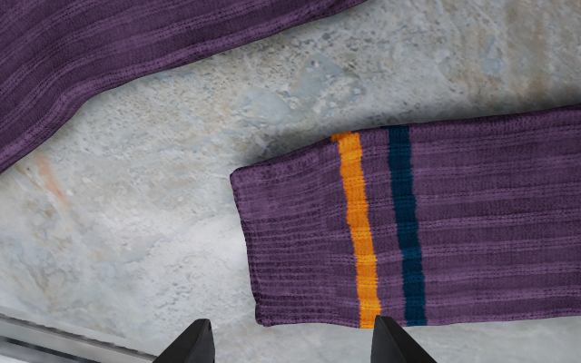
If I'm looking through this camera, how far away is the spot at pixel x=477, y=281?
The depth is 18.8cm.
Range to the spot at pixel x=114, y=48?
Roughly 18.2cm.
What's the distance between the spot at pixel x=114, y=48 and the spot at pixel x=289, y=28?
7.0cm or so.
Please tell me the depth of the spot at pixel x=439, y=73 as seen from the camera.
Roughly 18.3cm from the viewpoint.
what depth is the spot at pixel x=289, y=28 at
Around 18.3cm.
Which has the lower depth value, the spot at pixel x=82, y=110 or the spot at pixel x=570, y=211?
The spot at pixel x=570, y=211 is in front.
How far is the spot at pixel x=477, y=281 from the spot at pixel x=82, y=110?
18.6cm or so.
